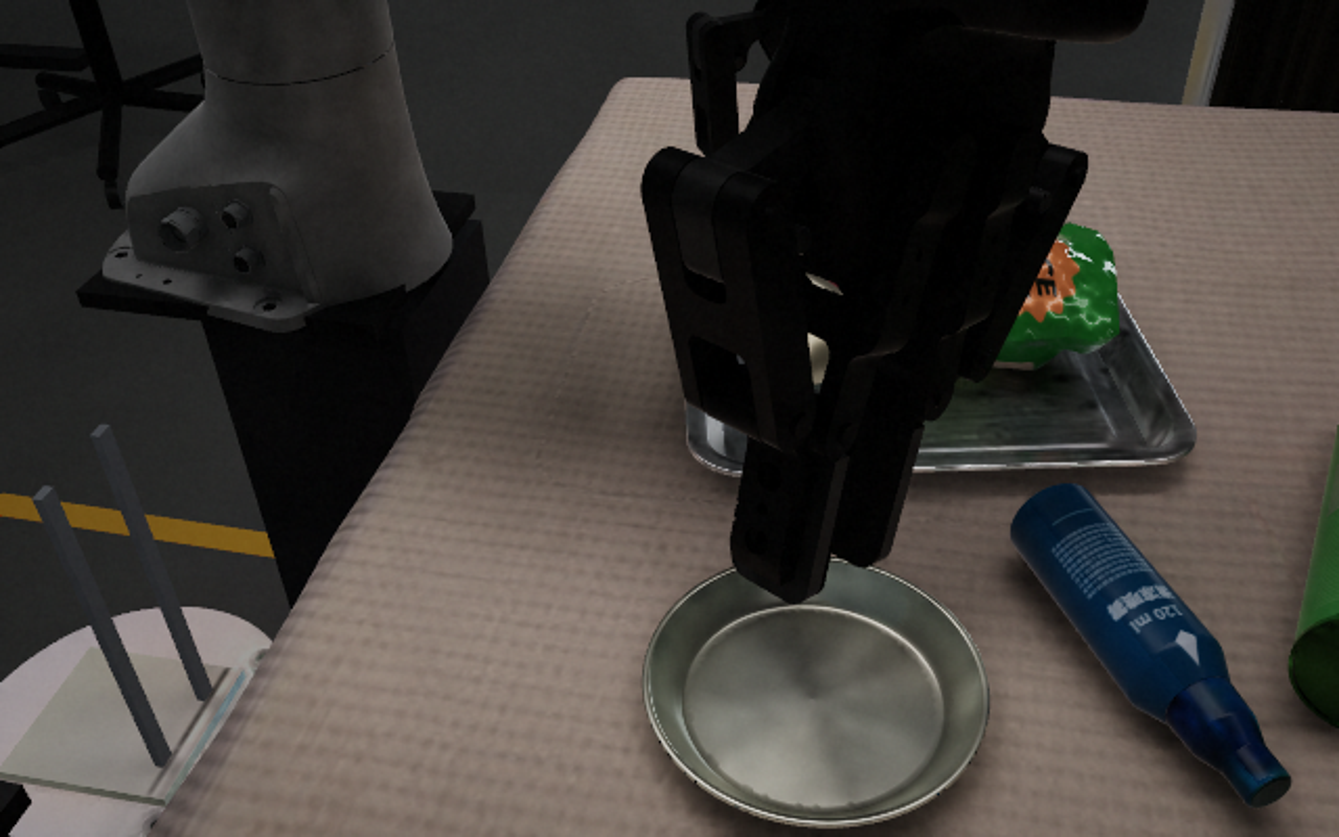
required jaw opening for the blue bottle at pixel [1111, 622] - 4.1 cm
